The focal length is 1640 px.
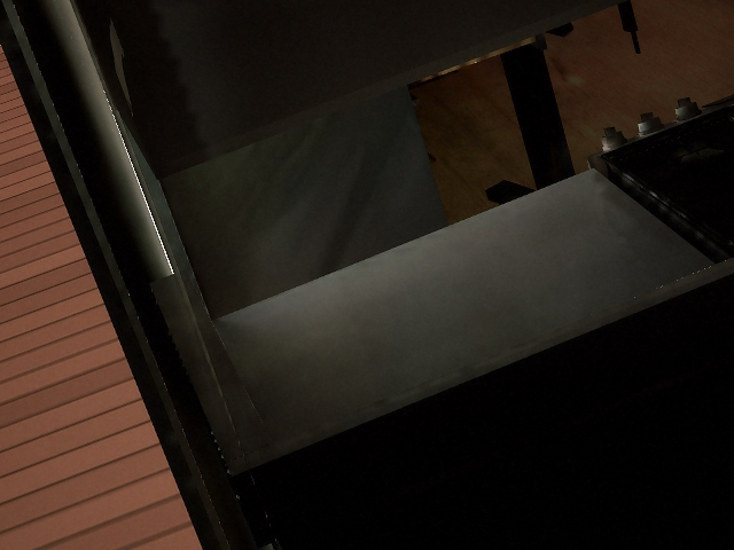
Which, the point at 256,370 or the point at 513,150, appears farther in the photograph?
the point at 513,150

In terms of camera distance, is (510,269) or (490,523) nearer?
(490,523)

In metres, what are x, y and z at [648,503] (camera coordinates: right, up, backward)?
(0.394, -0.320, -2.288)

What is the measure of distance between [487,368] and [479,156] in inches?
127.75

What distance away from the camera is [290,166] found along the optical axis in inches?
151.47

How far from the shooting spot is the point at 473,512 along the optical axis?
7.268ft

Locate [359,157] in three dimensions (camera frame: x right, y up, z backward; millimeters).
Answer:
(-18, 279, -3881)

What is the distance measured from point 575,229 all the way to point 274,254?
1422mm

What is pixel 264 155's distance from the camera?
3.820 m

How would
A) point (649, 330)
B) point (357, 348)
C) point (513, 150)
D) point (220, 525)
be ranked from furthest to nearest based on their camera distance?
point (513, 150) > point (220, 525) > point (357, 348) > point (649, 330)

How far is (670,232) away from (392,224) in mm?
1510

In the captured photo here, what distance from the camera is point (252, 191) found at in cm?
384.8

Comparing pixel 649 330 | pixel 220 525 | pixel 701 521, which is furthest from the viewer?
pixel 220 525

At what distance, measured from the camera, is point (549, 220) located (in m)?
2.667

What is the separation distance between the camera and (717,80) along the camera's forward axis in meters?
5.301

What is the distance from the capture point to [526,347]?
6.976 ft

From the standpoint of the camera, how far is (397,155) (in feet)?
12.802

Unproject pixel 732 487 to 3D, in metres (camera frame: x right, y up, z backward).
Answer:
(0.517, -0.301, -2.317)

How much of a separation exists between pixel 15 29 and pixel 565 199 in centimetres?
92.9

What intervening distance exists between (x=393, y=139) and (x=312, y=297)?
1273 millimetres

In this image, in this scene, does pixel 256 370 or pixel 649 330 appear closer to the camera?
pixel 649 330

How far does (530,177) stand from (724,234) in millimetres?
2642

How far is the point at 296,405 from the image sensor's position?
7.811 ft
